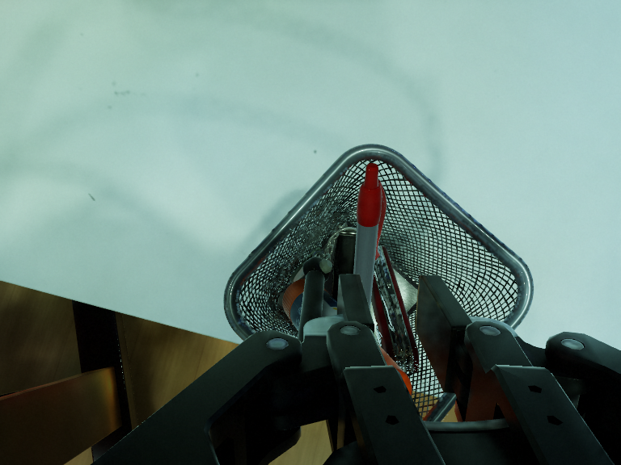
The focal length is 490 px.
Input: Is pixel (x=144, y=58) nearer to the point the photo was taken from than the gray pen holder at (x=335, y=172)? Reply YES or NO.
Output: NO.
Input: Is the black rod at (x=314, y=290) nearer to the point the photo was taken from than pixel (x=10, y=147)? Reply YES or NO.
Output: YES.
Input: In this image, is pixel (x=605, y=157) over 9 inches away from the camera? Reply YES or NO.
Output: YES.
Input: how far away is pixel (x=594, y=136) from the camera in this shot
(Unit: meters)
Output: 0.323 meters.
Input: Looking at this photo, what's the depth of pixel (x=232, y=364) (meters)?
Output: 0.109 meters.
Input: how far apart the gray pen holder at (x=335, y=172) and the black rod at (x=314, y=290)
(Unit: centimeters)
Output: 7.3 centimeters.
